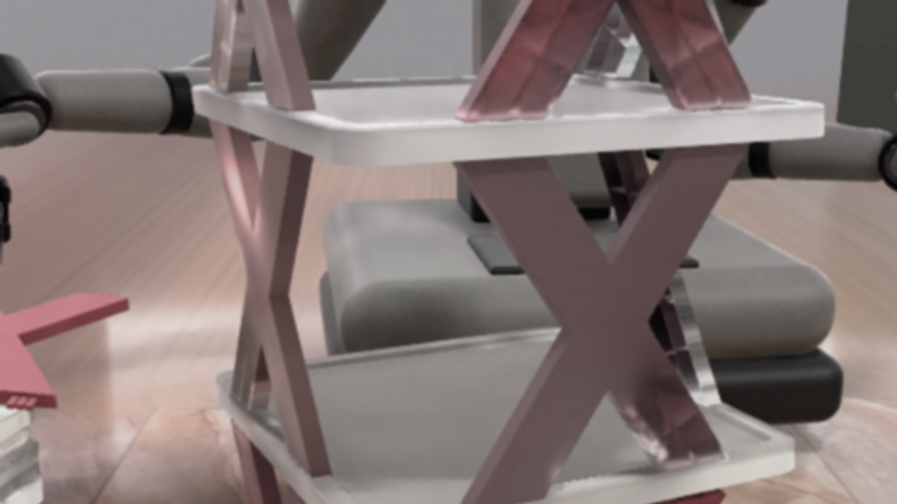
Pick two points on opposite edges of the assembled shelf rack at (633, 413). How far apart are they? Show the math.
Physical span ≈ 30.6 cm
Edges: (221, 404), (727, 404)
Span in the image = 727 - 221 = 506 px
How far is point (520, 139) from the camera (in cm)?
51.8
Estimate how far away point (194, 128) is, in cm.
118.6
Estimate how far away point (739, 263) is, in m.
1.131
